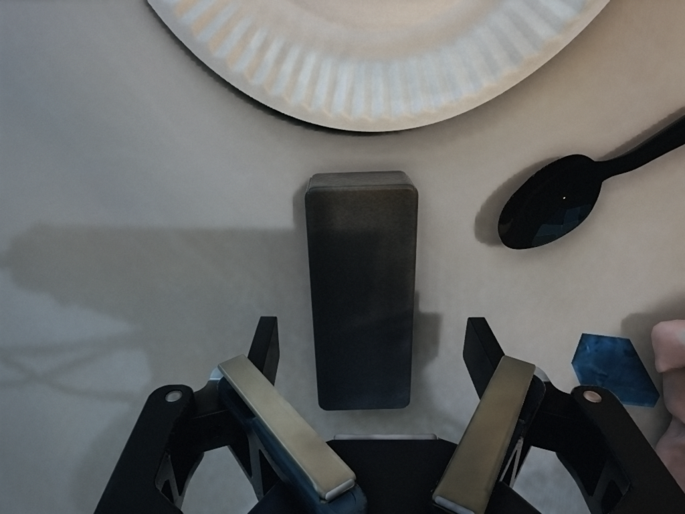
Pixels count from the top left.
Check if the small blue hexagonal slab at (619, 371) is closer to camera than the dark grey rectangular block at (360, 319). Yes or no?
no
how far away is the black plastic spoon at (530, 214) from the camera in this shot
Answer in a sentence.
The black plastic spoon at (530, 214) lies at roughly 0.220 m from the camera.
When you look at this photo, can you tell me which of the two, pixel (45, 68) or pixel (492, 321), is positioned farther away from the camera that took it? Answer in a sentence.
For pixel (45, 68) versus pixel (492, 321), the deeper object is pixel (492, 321).
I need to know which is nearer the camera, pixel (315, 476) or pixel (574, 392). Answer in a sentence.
Between pixel (315, 476) and pixel (574, 392), the lens is nearest to pixel (315, 476).
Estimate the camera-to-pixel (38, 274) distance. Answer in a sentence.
Measured from the camera, pixel (38, 274) is 0.239 m away.
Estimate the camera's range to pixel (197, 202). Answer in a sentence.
The estimated depth of pixel (197, 202) from the camera is 0.224 m.
